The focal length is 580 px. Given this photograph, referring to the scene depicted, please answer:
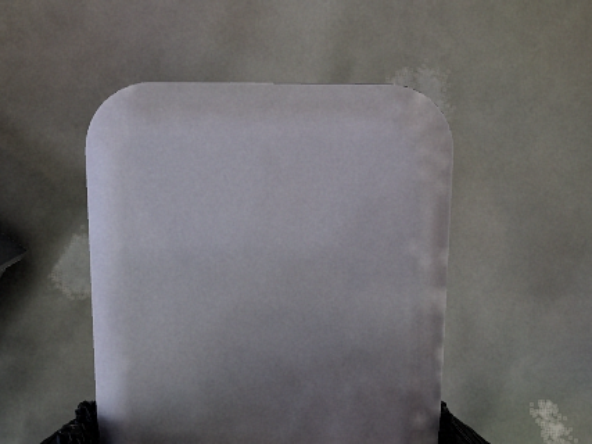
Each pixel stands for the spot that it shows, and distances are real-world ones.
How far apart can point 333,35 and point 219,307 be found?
0.147 meters

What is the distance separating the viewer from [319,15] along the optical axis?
199mm

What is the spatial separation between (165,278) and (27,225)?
0.512 ft

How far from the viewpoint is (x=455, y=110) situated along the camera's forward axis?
0.677ft

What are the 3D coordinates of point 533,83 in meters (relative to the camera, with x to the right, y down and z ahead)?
(0.083, -0.048, 0.206)

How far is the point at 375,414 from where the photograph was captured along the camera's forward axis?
0.078m

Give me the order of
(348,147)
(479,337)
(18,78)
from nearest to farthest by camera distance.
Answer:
(348,147) < (18,78) < (479,337)

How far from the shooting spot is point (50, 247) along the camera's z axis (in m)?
0.210

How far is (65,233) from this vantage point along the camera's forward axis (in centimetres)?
20.9

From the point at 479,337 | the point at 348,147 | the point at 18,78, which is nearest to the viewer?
the point at 348,147

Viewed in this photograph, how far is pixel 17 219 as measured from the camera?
208mm

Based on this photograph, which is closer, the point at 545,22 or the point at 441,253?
the point at 441,253

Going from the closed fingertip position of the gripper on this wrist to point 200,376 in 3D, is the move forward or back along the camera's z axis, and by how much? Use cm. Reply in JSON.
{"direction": "back", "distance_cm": 1.8}

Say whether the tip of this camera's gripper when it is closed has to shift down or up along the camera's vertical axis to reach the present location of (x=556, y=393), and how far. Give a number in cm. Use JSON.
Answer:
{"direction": "down", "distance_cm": 3.1}

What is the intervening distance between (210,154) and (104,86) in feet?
0.475

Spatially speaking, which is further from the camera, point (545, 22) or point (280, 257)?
point (545, 22)

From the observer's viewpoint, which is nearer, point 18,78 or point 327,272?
point 327,272

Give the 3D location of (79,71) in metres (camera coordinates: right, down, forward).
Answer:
(-0.074, -0.052, 0.199)

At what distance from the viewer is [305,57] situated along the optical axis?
20.1 centimetres

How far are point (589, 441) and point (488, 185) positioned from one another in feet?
0.365

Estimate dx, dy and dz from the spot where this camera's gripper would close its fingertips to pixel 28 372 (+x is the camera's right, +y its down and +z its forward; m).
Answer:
(-0.097, 0.022, 0.123)

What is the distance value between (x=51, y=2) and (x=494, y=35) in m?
0.151

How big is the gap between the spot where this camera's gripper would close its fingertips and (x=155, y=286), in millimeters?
36

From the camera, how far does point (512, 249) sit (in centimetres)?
21.6

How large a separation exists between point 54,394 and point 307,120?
0.192m

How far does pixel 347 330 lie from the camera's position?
0.076m

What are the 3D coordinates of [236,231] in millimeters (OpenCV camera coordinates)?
(-8, 1, 74)
